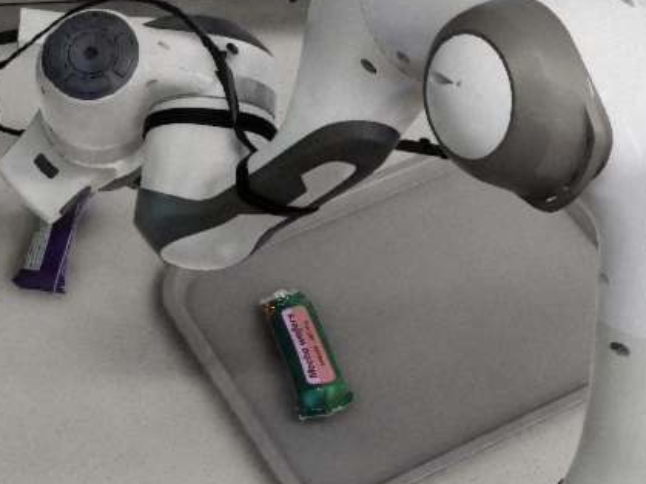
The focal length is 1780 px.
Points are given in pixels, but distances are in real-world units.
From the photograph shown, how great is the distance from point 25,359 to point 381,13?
60.0 centimetres

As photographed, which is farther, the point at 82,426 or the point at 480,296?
the point at 480,296

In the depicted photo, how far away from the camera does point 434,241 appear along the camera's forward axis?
1660 mm

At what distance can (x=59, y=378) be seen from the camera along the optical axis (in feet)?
5.033

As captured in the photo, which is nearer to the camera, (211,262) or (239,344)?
(211,262)

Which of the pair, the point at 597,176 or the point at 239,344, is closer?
the point at 597,176

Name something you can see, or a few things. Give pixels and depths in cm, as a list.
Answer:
- green chocolate bar (281, 305): 158.4 cm

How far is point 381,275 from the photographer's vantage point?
5.348ft

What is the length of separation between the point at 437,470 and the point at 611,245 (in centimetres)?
55.5

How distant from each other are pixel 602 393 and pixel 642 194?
0.115 metres

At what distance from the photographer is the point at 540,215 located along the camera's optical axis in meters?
1.691

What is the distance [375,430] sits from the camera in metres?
1.522

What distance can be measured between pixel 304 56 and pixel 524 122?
25.4 centimetres

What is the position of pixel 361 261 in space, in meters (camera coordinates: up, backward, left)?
(-0.018, -1.638, -0.035)

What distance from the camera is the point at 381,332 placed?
1589mm

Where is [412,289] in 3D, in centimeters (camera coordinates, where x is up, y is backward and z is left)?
(-4.3, -162.3, -8.1)

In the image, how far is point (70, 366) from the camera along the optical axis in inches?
60.76

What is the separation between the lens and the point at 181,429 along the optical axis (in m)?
1.512
